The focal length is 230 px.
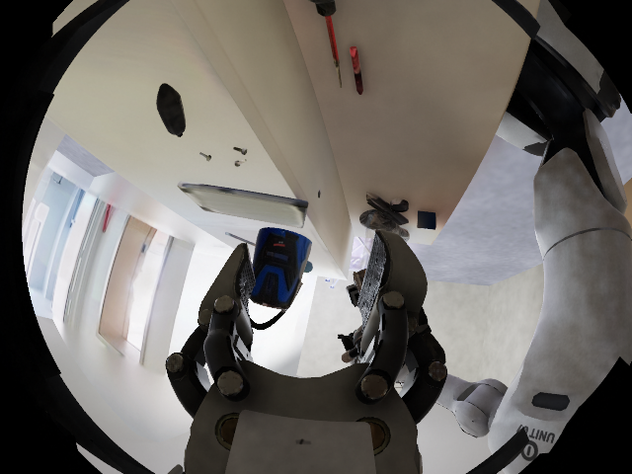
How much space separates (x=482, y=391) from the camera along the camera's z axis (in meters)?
0.356

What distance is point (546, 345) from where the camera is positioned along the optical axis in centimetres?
21.5

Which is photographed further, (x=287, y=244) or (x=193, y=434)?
(x=287, y=244)

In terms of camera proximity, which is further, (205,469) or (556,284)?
(556,284)

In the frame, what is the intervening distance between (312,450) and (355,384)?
0.025m

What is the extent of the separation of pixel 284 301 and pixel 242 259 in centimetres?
26.2

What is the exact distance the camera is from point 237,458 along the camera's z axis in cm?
4.2

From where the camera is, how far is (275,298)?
1.140 ft

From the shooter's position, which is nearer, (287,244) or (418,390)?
(418,390)

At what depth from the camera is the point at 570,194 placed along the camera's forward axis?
229 millimetres

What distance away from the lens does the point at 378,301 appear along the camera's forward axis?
0.085 m

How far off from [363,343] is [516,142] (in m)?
1.053

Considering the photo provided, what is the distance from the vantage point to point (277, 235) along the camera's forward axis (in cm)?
36.6

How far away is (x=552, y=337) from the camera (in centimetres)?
21.1

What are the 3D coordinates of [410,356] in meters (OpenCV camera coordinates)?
(0.039, 0.050, 0.083)

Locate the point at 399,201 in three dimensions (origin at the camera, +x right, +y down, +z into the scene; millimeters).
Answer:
(183, -77, 486)

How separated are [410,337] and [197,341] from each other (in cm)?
8.9
